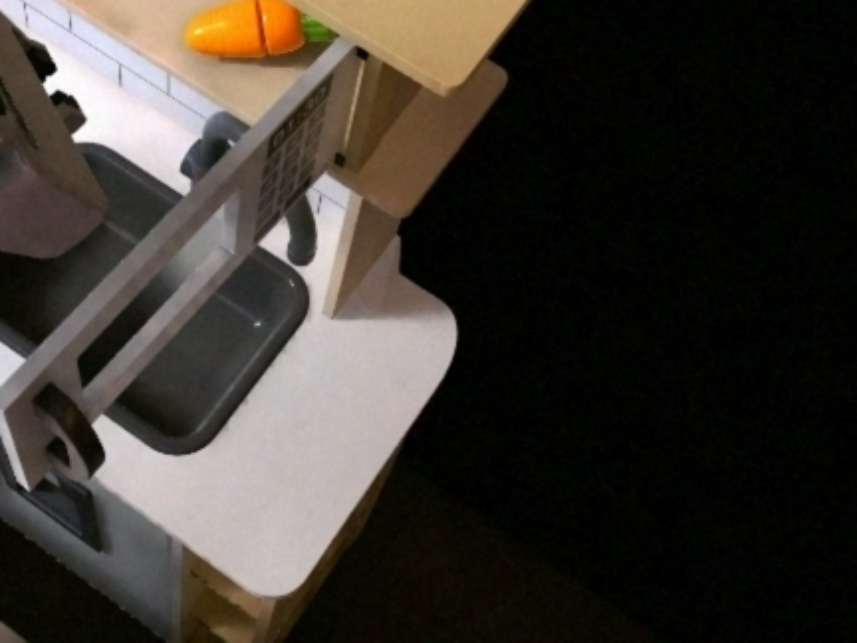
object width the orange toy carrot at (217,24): 3 cm
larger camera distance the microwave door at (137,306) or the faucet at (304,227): The faucet
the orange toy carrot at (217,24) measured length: 5 cm
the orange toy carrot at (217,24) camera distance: 82 cm
